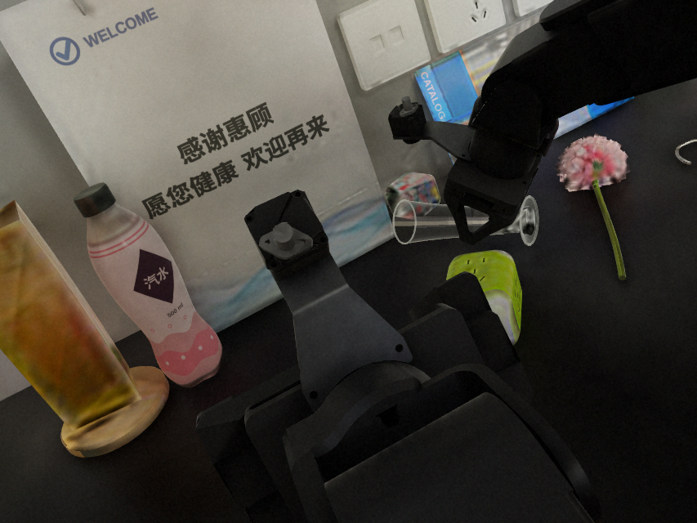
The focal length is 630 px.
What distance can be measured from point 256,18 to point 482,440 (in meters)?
0.47

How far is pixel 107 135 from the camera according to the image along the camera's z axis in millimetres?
534

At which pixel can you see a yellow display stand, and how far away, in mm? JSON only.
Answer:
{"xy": [97, 411], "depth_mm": 575}

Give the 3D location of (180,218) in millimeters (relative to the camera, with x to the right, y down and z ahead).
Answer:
(-161, -41, 596)

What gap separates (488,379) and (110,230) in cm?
40.2

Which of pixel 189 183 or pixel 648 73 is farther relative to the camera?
pixel 189 183

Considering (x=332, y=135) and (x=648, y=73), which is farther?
(x=332, y=135)

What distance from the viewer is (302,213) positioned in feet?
0.78

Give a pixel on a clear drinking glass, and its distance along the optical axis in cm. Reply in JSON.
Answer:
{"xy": [422, 216], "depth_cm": 63.9}

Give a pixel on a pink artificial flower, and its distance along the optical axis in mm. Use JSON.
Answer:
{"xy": [582, 172], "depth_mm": 643}

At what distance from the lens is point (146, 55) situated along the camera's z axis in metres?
0.52

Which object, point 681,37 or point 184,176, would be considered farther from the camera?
point 184,176

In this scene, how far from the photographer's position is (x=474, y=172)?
1.774 feet

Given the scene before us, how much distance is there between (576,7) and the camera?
16.15 inches

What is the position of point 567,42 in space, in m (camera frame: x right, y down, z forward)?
(0.149, -0.149, 0.428)

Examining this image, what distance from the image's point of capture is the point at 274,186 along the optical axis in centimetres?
61.9

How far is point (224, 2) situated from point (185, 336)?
0.29 m

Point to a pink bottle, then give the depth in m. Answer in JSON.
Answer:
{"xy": [173, 328], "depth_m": 0.568}

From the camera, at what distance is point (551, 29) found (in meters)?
0.44

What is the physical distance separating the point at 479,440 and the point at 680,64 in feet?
1.05

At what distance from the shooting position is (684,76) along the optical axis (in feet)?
1.31
